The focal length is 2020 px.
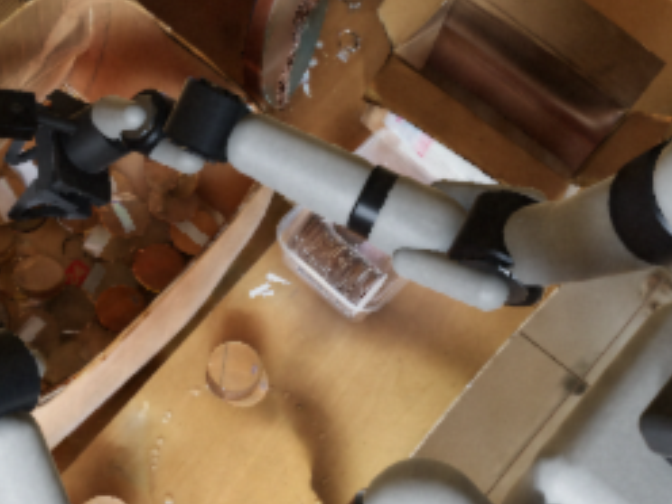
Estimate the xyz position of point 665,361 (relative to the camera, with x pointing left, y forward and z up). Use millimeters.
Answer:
(-225, 1390, -75)

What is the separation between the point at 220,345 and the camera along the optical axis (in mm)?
1838

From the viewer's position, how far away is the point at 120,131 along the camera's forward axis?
1792 mm

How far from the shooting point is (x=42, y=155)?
1846 mm

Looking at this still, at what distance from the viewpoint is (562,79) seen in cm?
192.8

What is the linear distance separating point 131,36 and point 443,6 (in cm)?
29.5

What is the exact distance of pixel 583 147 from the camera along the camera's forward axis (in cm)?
198.3

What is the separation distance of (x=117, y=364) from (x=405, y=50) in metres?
0.42

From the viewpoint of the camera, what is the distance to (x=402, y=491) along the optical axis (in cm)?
128.4

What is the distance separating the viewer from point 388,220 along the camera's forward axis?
1.71 meters

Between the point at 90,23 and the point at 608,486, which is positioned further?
the point at 90,23

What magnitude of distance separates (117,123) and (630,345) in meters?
0.57

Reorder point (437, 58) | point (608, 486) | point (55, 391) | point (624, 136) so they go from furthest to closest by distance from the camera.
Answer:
point (437, 58), point (624, 136), point (55, 391), point (608, 486)

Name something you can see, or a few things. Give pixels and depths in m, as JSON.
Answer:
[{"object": "open cardboard box", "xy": [583, 74], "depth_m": 1.905}]

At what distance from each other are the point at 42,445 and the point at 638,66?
75.5cm

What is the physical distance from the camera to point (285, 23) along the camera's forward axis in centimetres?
190.5

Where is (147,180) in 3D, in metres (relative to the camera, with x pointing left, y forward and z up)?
(0.186, 1.988, 0.071)

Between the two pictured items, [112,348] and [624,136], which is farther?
[624,136]
